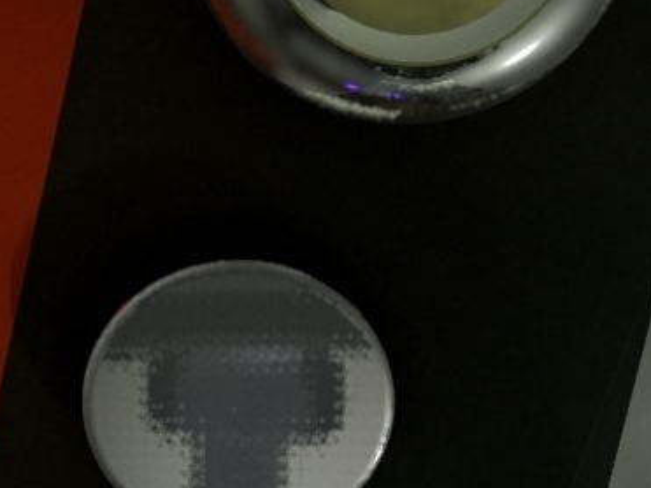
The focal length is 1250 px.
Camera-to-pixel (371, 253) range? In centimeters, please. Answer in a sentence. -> Pixel (371, 253) is at a depth of 25.9cm.
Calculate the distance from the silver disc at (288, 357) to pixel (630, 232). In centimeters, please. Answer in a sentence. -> The segment joining the silver disc at (288, 357) and pixel (630, 232) has a length of 7.5cm.
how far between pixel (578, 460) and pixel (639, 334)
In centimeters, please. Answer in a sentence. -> The direct distance between pixel (578, 460) and pixel (639, 334) works out to 5.3cm.
